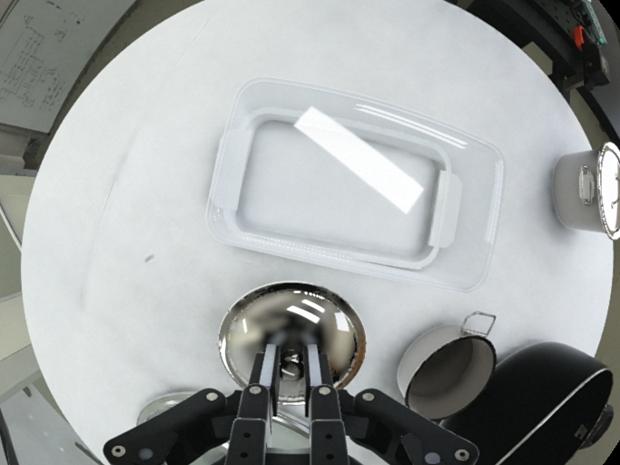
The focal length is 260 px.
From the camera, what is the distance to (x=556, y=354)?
156 mm

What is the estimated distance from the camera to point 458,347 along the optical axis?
20.3 cm

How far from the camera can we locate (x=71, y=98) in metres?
0.861

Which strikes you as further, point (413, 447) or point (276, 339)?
point (276, 339)

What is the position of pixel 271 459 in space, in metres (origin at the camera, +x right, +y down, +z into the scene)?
(-0.011, 0.075, 0.064)

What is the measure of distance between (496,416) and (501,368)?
0.186ft

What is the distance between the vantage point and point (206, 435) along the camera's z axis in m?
0.089

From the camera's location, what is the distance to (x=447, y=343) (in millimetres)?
168

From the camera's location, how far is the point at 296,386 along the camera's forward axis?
0.487ft

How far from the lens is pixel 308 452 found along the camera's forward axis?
0.224 ft

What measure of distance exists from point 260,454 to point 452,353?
0.691 feet

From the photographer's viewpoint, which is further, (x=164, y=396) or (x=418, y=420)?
(x=164, y=396)

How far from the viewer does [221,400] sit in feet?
0.293

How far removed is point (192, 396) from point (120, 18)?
164.7 centimetres

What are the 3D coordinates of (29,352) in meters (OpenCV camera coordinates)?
(-0.734, 0.319, 0.352)

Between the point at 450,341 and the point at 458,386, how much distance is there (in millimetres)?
89

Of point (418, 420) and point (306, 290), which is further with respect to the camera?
point (306, 290)

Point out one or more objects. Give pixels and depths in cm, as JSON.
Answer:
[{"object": "small steel pot", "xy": [449, 386], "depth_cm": 20.7}, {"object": "clear rectangular container", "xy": [388, 200], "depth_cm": 10.3}]
